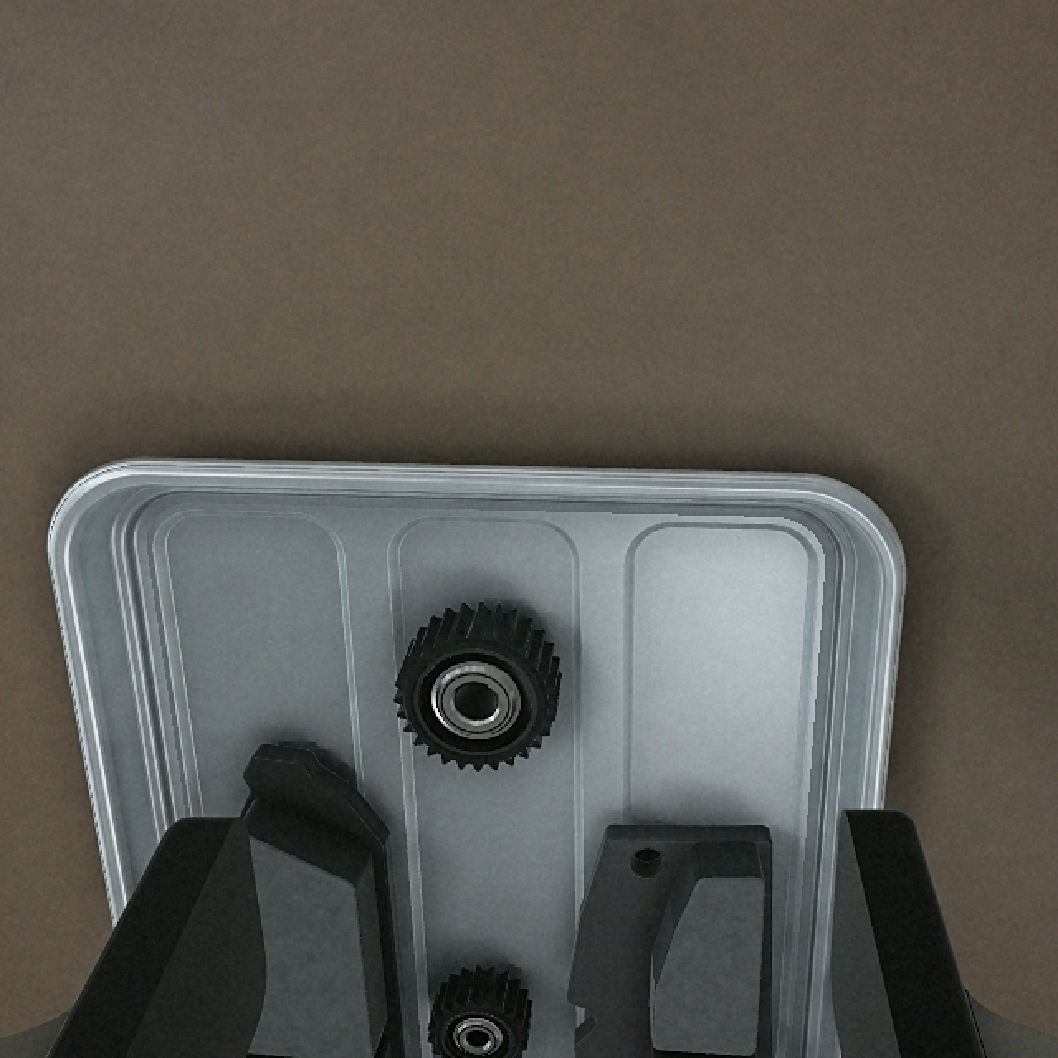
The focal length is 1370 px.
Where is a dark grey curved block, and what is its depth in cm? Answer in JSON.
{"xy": [703, 967], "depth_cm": 25.6}
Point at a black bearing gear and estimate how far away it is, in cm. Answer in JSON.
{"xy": [460, 662], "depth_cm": 23.7}
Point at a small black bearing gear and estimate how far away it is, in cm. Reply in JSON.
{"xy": [465, 1002], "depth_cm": 26.9}
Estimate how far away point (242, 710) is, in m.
0.257
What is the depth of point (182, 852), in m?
0.117
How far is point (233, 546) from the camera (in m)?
0.244
